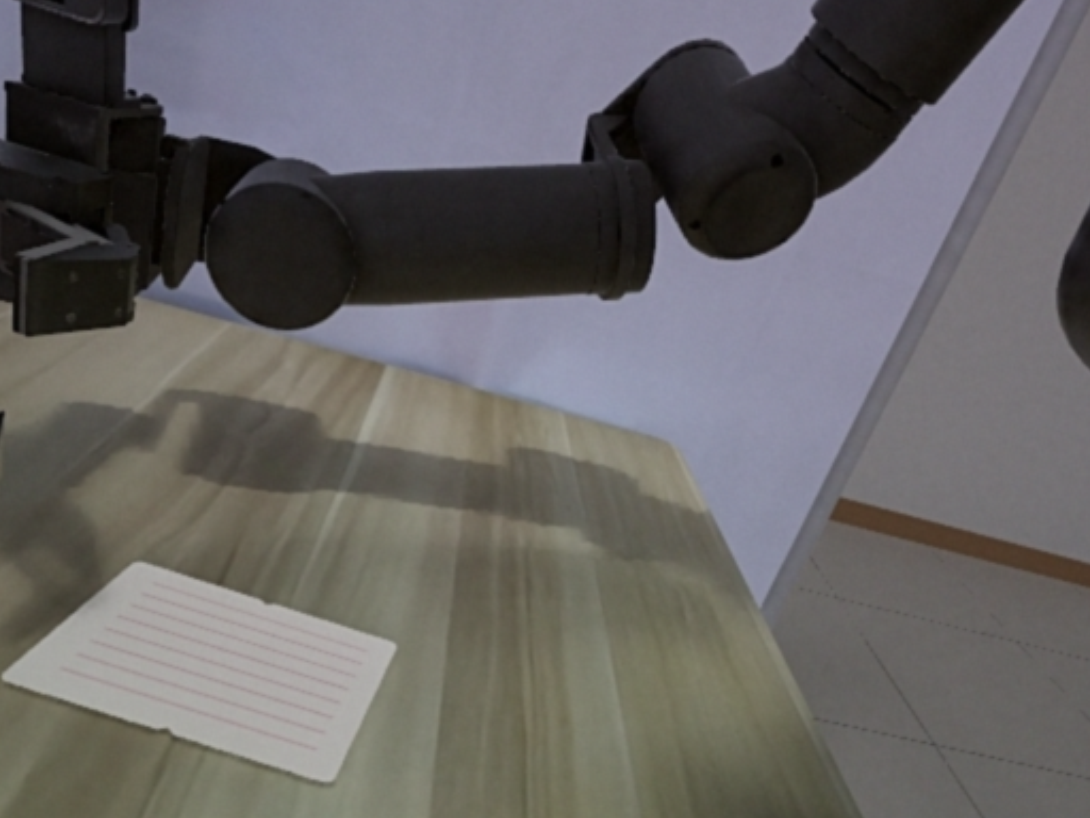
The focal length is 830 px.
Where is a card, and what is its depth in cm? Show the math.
Pixel: (199, 646)
Endpoints: (67, 619), (366, 715)
Size in the image = sqrt((366 - 67)^2 + (715 - 619)^2) = 314 px
Physical size ≈ 13.6 cm
Depth = focal length * physical size / size in the image = 830 * 13.6 / 314 = 35.9 cm
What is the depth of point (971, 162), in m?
0.72
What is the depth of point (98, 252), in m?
0.30
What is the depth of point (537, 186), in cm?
46.3
